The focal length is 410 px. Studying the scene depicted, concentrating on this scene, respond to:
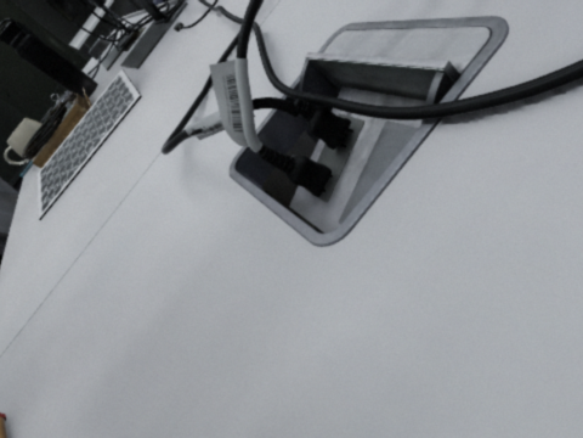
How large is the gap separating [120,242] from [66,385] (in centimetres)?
14.3

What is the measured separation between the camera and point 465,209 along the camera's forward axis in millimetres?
178

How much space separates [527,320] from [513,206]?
47 millimetres

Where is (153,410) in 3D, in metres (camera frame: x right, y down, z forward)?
(-0.083, 0.115, 0.239)

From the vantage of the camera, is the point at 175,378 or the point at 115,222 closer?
the point at 175,378

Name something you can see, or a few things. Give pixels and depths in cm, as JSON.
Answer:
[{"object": "plug", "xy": [317, 177], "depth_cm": 31.6}, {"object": "power outlet hatch lid", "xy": [368, 62], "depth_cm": 26.4}, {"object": "flat rectangular panel", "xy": [73, 158], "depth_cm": 77.0}]

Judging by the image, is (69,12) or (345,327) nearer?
(345,327)

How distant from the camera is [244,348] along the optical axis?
218 millimetres

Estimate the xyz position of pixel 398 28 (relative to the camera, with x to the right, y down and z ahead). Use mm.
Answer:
(73, -129, 282)

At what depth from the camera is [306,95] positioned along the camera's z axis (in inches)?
11.84

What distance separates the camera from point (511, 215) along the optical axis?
0.537 feet

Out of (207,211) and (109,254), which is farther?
(109,254)

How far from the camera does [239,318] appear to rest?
0.233 metres

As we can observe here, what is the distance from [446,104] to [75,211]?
0.570 metres

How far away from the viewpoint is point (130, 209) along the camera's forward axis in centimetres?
44.6

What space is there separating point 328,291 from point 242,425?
7.6 cm

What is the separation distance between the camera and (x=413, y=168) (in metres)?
0.209

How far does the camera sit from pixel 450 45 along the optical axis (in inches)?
9.33
